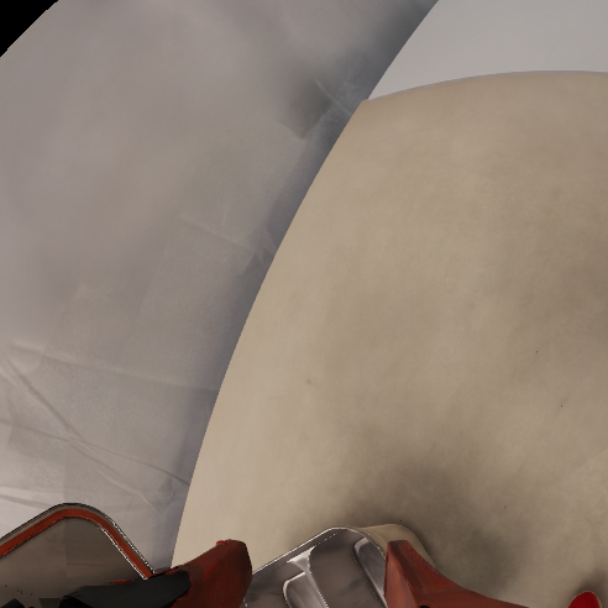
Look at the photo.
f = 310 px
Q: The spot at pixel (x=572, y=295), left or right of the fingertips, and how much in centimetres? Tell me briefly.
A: For the spot at pixel (x=572, y=295): 17.5 cm to the right.
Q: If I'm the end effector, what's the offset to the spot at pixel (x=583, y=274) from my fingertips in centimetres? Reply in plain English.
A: 18.6 cm to the right, 14.2 cm up and 7.3 cm forward to reach the spot at pixel (x=583, y=274).
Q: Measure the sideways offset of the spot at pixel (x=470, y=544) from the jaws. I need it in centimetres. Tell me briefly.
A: For the spot at pixel (x=470, y=544): 10.2 cm to the right.
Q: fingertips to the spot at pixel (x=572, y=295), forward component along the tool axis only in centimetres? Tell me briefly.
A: Something like 7.8 cm.
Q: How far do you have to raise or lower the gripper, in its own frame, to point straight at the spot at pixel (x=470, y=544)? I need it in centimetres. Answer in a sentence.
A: The TCP, moving up or down in the gripper frame to center on the spot at pixel (x=470, y=544), needs to go 5.3 cm down.
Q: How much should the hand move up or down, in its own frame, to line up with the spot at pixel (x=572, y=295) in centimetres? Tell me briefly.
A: Should be 12.6 cm up.
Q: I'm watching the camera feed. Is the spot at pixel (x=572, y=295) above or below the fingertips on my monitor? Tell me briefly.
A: The spot at pixel (x=572, y=295) appears above the fingertips in the image.
